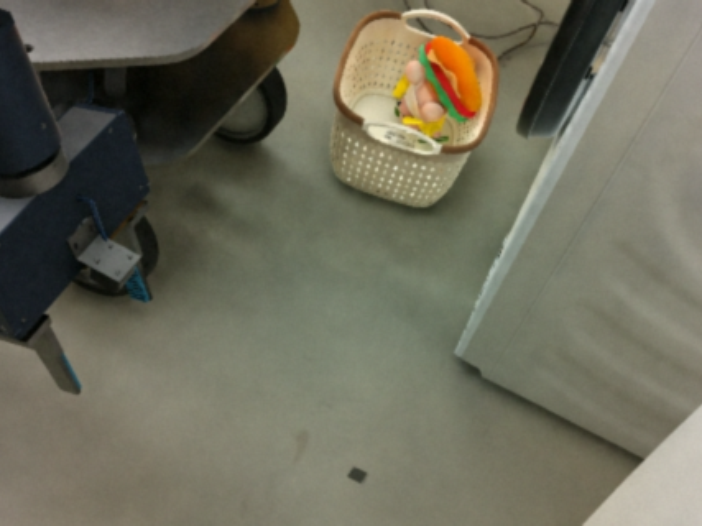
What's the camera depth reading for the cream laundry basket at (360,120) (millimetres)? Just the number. 1202
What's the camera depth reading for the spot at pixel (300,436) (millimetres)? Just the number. 1051
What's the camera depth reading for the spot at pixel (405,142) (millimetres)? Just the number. 1412
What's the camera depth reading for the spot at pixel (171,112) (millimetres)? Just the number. 986
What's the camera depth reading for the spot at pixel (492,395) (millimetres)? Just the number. 1147
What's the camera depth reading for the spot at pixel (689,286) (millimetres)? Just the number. 904
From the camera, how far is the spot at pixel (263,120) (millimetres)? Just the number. 1272
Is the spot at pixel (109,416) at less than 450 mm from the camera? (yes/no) No.
